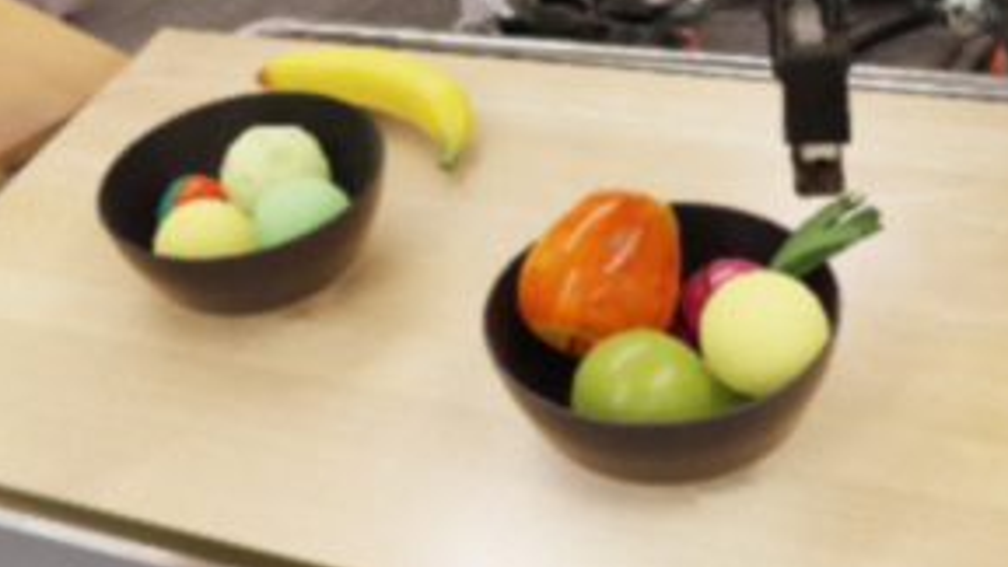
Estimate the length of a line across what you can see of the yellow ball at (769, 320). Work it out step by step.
True span ≈ 5.7 cm
Opposite edges: (716, 374), (803, 287)
Apparent span = sqrt((803 - 716)^2 + (374 - 287)^2) = 123 px
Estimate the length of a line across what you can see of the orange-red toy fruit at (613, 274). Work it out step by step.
True span ≈ 7.7 cm
Opposite edges: (521, 274), (679, 274)
Apparent span = 679 - 521 = 158 px
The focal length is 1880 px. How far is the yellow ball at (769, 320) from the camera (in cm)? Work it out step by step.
Distance from the camera = focal length * true span / apparent span = 1880 * 5.7 / 123 = 87.1 cm
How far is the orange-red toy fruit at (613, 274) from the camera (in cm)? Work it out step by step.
Distance from the camera = focal length * true span / apparent span = 1880 * 7.7 / 158 = 91.6 cm
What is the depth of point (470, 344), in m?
1.02
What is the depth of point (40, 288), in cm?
114.8
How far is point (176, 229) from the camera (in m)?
1.06
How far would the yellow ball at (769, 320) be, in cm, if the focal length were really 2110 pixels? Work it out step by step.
Distance from the camera = focal length * true span / apparent span = 2110 * 5.7 / 123 = 97.8 cm
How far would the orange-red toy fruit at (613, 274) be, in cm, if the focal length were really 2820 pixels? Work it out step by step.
Distance from the camera = focal length * true span / apparent span = 2820 * 7.7 / 158 = 137.4 cm
